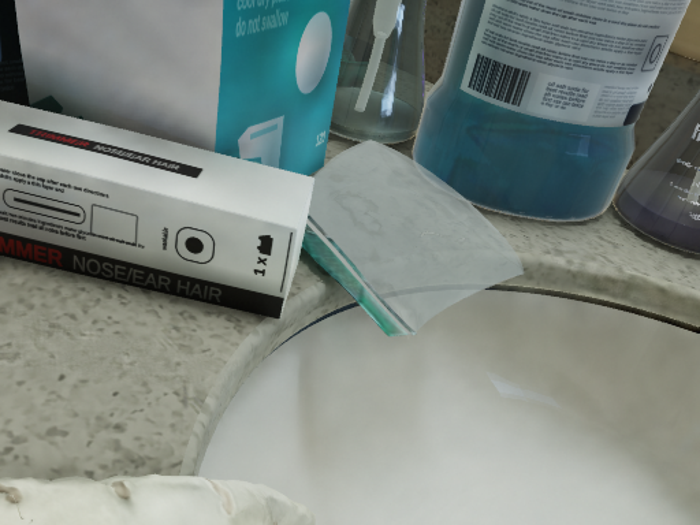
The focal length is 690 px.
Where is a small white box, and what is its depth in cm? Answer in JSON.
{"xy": [196, 227], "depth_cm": 24.4}
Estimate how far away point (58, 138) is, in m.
0.26
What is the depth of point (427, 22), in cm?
53.0
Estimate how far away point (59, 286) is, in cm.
25.3
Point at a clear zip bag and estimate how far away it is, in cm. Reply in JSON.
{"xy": [382, 250], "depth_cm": 30.5}
